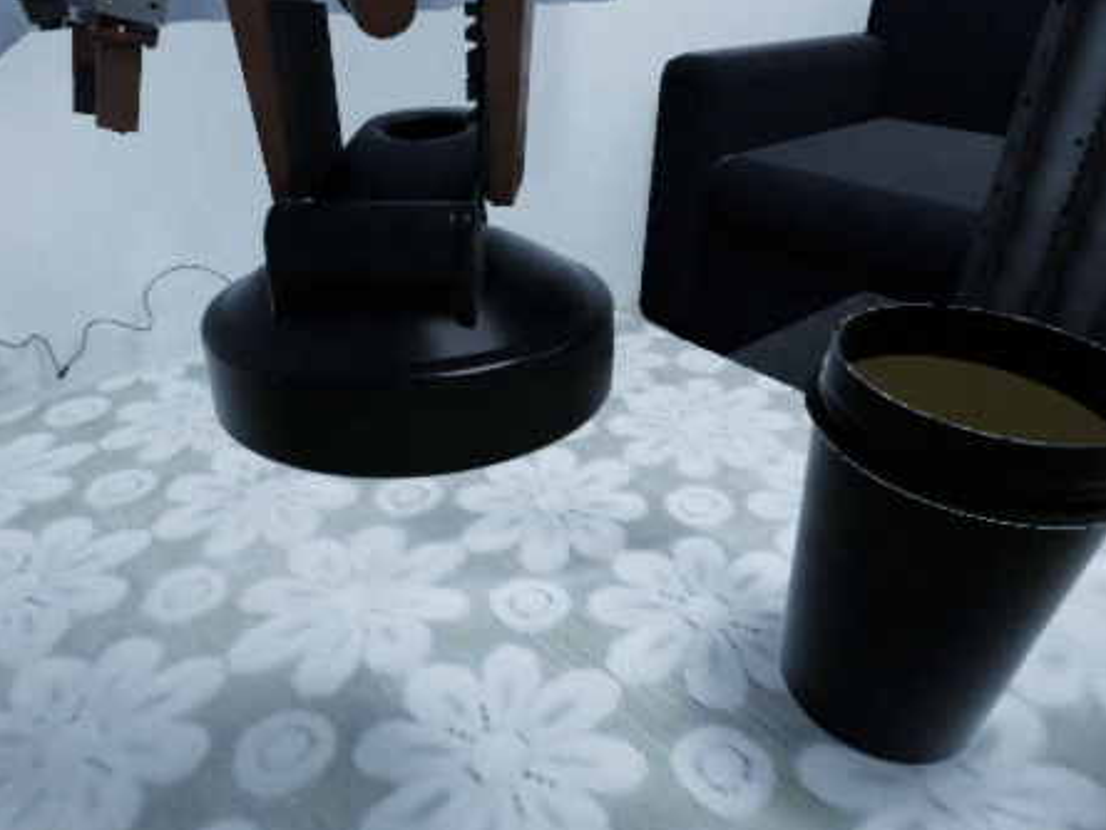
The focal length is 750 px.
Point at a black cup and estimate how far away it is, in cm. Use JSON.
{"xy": [913, 595], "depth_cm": 20.8}
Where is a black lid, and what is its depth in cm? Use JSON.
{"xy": [443, 354], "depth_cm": 13.3}
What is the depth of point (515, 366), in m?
0.134
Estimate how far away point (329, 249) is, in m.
0.134
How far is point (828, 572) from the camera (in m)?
0.229
